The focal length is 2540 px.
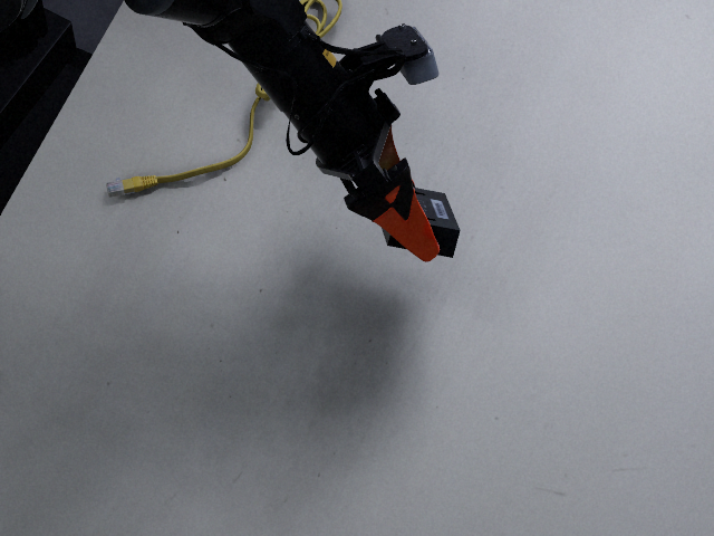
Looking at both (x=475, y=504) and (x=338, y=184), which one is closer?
(x=475, y=504)

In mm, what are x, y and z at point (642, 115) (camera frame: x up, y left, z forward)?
(127, -237, 2107)

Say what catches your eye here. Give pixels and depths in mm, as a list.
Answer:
- yellow cord (123, 189): 2068 mm

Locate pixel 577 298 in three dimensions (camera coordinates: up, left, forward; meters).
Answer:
(-0.024, -0.176, 2.024)

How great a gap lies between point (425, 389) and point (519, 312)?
10.1cm

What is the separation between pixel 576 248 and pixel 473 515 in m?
0.249

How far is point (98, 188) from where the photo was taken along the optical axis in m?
2.080

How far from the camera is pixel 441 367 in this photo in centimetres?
199.5

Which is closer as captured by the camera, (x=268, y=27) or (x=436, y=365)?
(x=268, y=27)

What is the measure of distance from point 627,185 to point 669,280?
93mm

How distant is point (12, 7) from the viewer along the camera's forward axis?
1.699 m

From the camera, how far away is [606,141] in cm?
209.5

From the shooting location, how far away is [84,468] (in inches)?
77.04

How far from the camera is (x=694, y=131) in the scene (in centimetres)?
209.9

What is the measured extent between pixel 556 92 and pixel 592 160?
72 mm

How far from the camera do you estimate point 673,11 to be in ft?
7.078

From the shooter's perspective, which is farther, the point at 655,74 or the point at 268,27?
the point at 655,74

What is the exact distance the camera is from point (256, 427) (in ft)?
6.470
